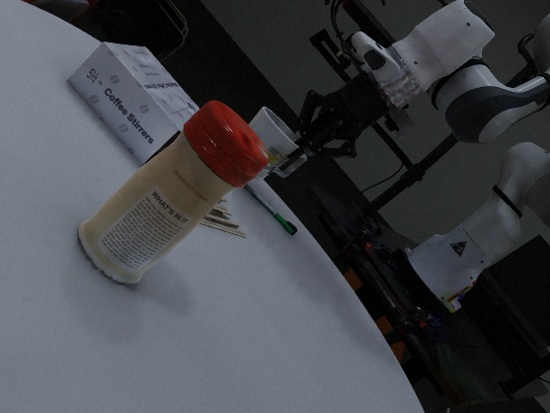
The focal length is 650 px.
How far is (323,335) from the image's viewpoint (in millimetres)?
901

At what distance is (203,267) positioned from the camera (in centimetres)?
74.3

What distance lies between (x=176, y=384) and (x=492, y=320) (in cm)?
161.5

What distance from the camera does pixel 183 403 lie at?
52.7 cm

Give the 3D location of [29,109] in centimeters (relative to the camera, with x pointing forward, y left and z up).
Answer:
(67.1, 25.6, 10.1)

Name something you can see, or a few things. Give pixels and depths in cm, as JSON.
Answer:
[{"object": "black rectangular equipment", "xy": [532, 300], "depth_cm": 222.3}, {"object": "creamer bottle", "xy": [117, 244], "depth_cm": 55.6}]

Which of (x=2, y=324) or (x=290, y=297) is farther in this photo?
(x=290, y=297)

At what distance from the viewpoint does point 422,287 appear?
4.778ft

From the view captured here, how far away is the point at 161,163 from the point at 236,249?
1.089 feet

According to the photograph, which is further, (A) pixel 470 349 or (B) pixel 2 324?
(A) pixel 470 349

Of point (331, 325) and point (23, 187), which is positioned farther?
point (331, 325)

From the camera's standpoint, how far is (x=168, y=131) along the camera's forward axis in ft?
2.588

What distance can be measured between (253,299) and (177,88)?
32.0cm

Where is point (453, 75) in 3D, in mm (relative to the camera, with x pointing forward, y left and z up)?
(997, -273, 200)

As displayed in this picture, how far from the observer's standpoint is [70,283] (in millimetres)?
519

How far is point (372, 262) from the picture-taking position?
56.25 inches

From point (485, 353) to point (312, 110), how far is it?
105.8cm

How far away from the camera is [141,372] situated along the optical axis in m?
0.511
